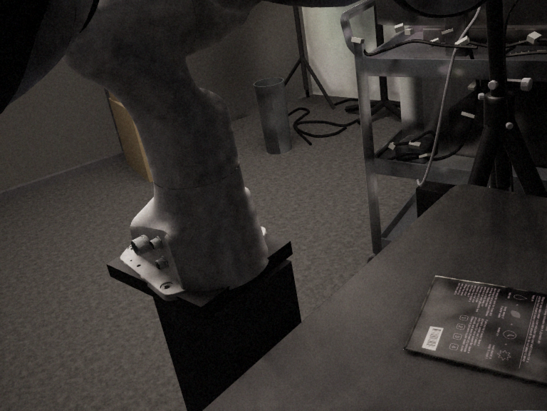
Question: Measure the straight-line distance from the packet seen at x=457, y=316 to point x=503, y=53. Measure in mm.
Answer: Best guess: 550 mm.

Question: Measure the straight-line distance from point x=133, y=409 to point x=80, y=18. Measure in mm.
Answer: Best guess: 1642 mm.

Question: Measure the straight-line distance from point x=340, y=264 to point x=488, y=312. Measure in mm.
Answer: Best guess: 1635 mm.

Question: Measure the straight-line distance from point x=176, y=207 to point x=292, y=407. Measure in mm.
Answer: Best guess: 273 mm.

